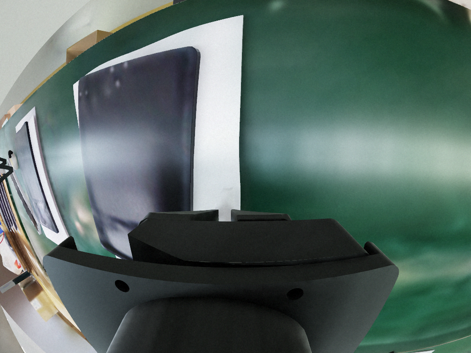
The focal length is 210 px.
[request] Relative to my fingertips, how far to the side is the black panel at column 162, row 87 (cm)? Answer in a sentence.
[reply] The sideways correction needed to align the end effector with the black panel at column 162, row 87 is 5 centimeters left.
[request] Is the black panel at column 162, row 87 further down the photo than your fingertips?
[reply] No.
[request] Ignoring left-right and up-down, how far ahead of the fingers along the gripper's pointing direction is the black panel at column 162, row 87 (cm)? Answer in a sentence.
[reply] Along the tool axis, the black panel at column 162, row 87 sits beyond the tool tip by 1 centimeter.
